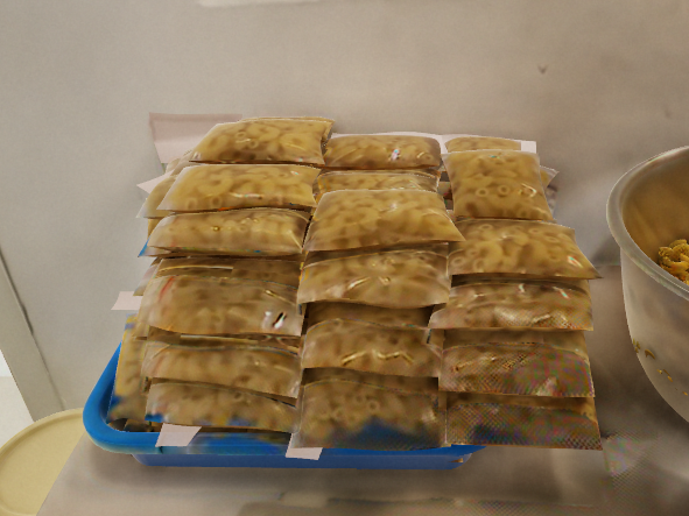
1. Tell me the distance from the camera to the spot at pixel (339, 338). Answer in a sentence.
The estimated depth of the spot at pixel (339, 338) from the camera is 31.2 centimetres.
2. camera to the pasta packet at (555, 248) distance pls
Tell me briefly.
The pasta packet at (555, 248) sits 30.4 centimetres from the camera.
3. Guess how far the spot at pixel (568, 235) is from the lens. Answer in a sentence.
Relative to the camera, the spot at pixel (568, 235) sits at a depth of 31.9 centimetres.
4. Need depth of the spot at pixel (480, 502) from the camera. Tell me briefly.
The spot at pixel (480, 502) sits 32.7 centimetres from the camera.
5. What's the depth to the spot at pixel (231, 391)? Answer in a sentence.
From where the picture was taken, the spot at pixel (231, 391) is about 32.1 centimetres away.
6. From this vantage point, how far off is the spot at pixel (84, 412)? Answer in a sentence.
The z-distance from the camera to the spot at pixel (84, 412) is 34.8 centimetres.
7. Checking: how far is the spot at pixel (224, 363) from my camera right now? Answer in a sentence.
The estimated depth of the spot at pixel (224, 363) from the camera is 31.9 centimetres.
